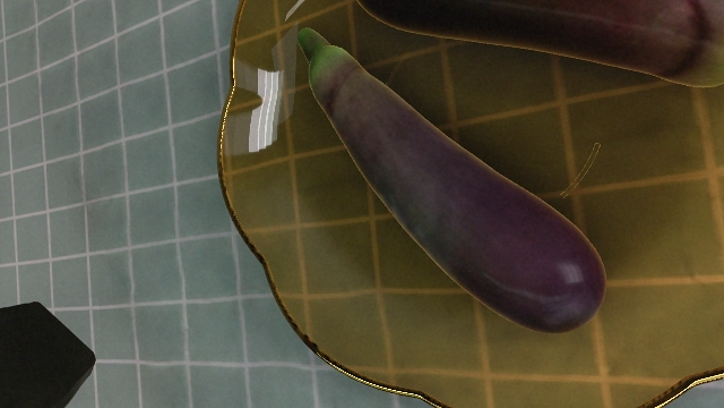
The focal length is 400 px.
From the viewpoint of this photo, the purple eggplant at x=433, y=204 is 14.6 centimetres away.
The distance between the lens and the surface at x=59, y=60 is 32.1 centimetres.
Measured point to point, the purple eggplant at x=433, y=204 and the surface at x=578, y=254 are 5.0 centimetres apart.
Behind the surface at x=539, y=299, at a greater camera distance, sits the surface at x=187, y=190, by 13.5 centimetres.
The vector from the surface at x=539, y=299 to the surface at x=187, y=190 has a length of 22.2 centimetres.
